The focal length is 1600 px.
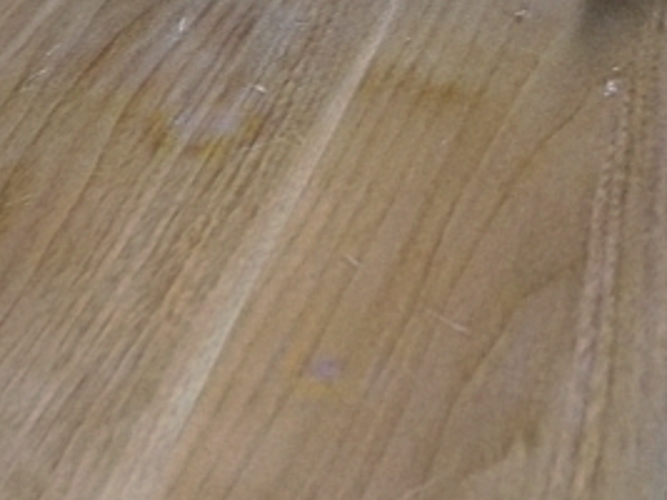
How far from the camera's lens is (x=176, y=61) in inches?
19.52

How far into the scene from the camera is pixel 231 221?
0.429 meters

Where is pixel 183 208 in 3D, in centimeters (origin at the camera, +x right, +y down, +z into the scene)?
(-4.0, -1.1, 43.3)

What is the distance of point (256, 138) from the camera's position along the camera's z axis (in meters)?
0.461

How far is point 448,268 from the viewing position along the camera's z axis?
413 millimetres

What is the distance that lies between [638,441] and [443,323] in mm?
59

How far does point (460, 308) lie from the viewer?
40.0 cm

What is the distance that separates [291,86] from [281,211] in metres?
0.065

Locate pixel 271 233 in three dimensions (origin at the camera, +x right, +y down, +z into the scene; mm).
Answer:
(-17, -4, 424)

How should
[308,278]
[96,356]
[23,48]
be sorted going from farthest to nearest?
[23,48] > [308,278] > [96,356]

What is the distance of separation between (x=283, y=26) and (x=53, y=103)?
8.2cm

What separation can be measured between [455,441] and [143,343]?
0.264ft

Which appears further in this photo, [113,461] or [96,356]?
[96,356]

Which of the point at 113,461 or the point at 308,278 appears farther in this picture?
the point at 308,278

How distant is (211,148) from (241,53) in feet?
0.178

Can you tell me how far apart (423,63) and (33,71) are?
0.119 metres

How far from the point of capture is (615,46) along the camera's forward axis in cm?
50.7

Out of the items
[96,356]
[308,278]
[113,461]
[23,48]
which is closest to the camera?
[113,461]

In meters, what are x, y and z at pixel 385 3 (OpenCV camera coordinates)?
(0.017, -0.080, 0.527)

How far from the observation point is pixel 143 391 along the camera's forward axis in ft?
1.226

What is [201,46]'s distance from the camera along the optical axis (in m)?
0.503

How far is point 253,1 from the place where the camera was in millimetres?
527
